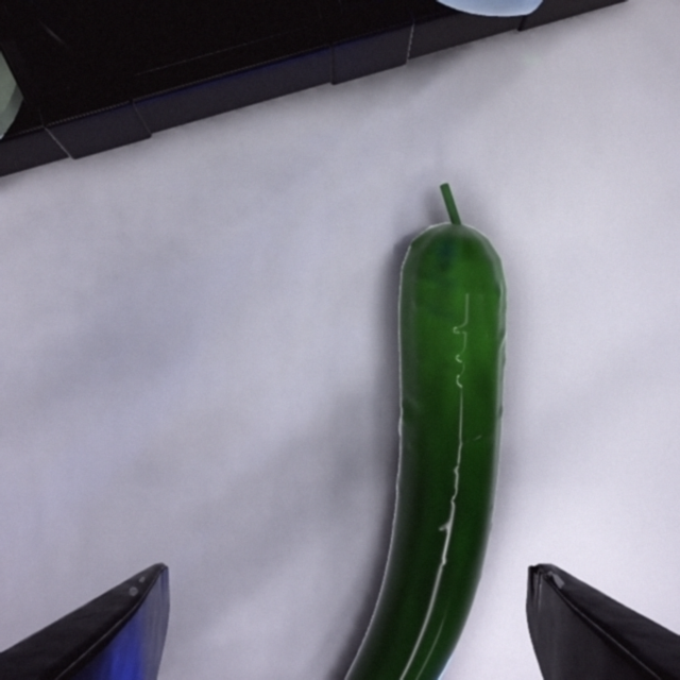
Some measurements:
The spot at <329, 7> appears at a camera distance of 20.0cm.
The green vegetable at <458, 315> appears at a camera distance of 17.9cm.
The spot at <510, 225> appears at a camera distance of 21.5cm.
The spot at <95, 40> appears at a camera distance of 22.1cm.
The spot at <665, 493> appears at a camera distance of 20.0cm.
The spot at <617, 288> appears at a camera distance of 21.2cm.
